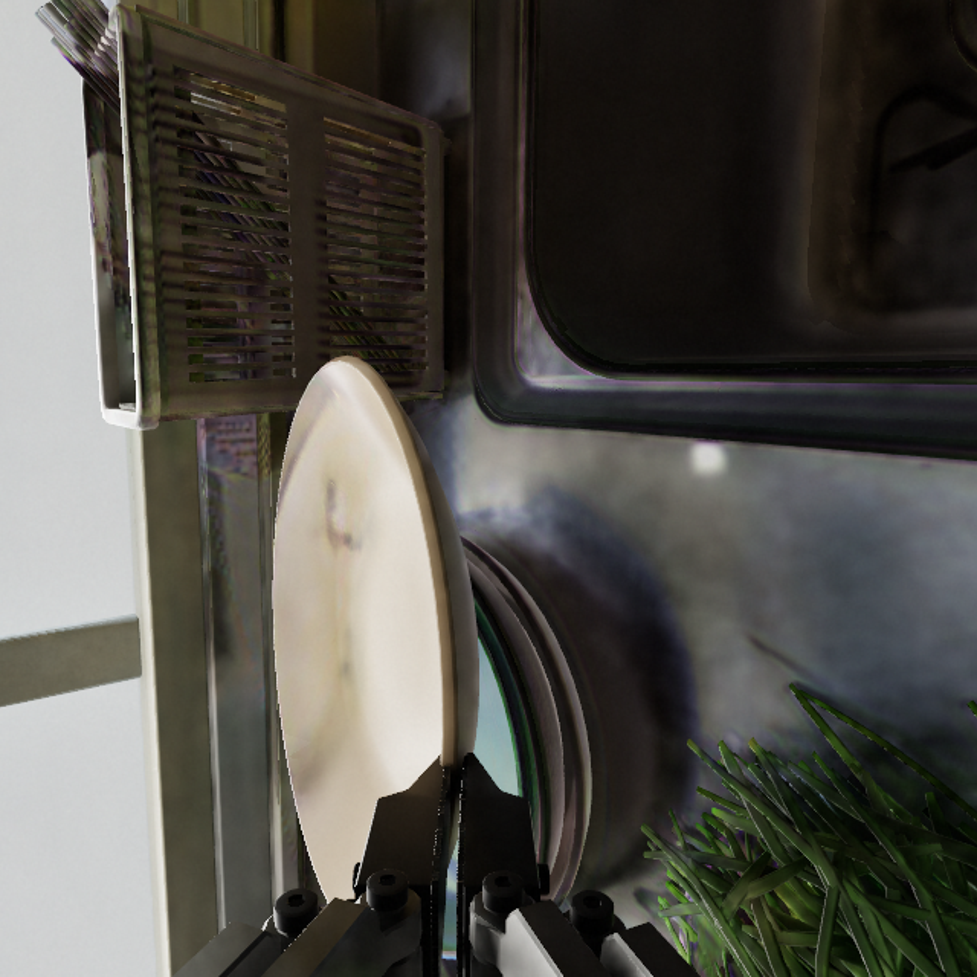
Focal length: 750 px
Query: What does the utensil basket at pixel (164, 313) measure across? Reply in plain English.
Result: Approximately 17.3 centimetres.
